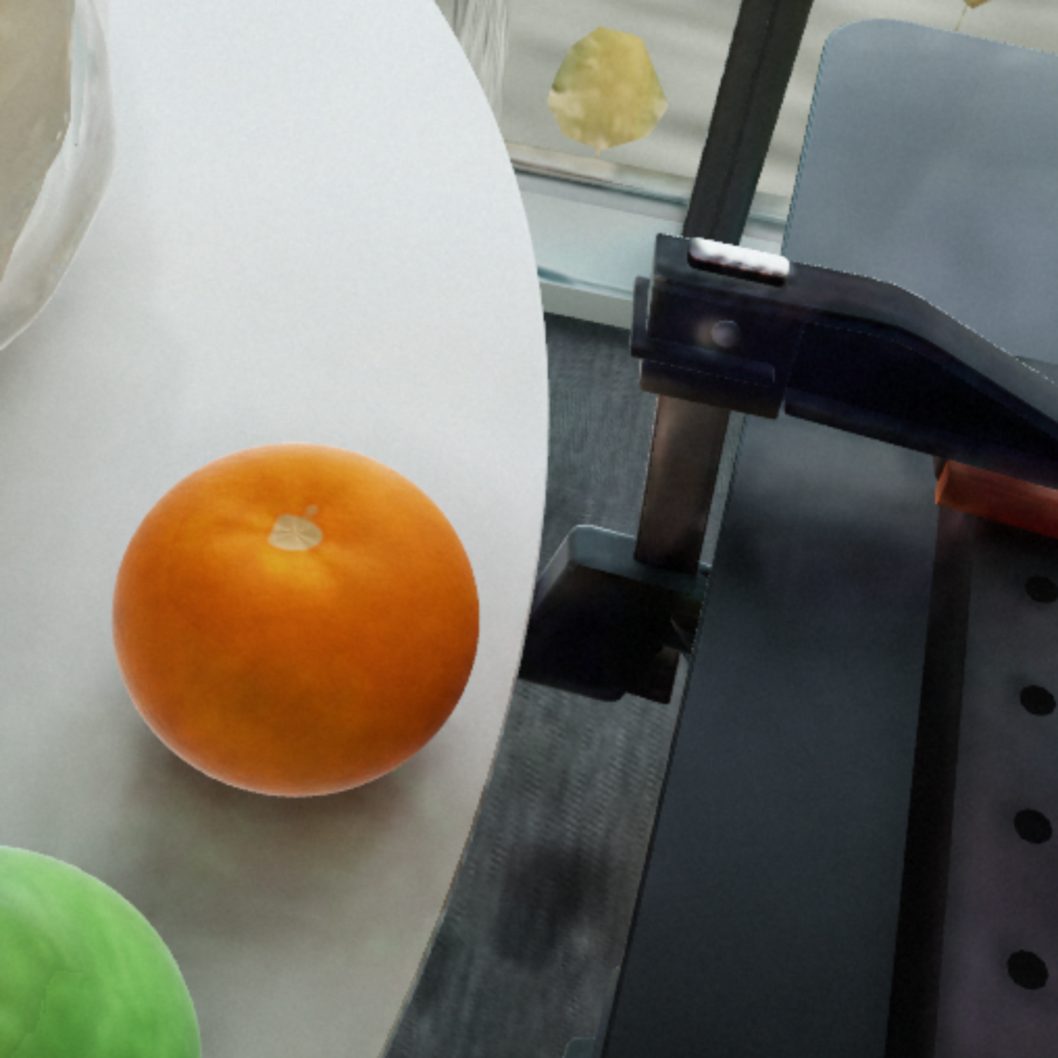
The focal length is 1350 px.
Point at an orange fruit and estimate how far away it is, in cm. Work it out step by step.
Pixel: (248, 600)
Edge pixels: (110, 619), (478, 619)
Size in the image = 478 - 110 = 368 px
True size ≈ 7.2 cm
Depth = focal length * true size / size in the image = 1350 * 7.2 / 368 = 26.4 cm
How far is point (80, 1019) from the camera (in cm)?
19.2
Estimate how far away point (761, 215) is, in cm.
157.1
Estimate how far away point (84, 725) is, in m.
0.30
